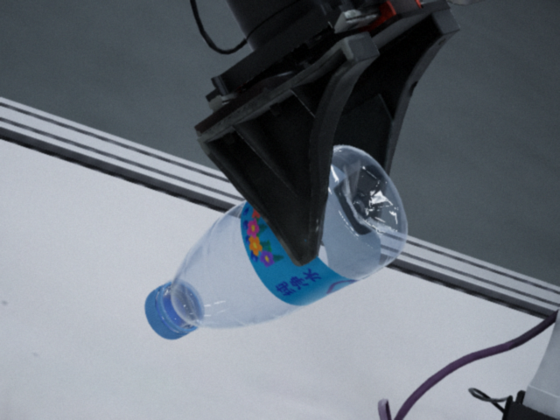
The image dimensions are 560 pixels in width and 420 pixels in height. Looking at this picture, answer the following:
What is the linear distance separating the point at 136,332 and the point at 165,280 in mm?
98

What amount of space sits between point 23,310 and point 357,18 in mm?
587

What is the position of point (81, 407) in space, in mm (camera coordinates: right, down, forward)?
(-160, 160, 1012)

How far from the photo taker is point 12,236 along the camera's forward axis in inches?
45.33

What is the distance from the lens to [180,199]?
1.34m

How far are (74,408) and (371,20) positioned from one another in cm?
53.0

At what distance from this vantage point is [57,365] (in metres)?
1.04

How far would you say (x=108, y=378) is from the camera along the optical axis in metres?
1.05

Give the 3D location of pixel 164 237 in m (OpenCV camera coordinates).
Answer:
(-0.117, 0.028, 1.266)

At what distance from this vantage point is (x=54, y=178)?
126.0 cm

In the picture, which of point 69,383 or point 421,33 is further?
point 69,383

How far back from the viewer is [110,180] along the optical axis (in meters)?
1.30

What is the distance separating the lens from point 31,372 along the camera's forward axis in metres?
1.02

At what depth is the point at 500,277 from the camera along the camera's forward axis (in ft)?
5.03

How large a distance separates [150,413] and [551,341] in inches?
13.47

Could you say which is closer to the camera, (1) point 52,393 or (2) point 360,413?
(1) point 52,393

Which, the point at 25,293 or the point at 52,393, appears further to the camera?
the point at 25,293
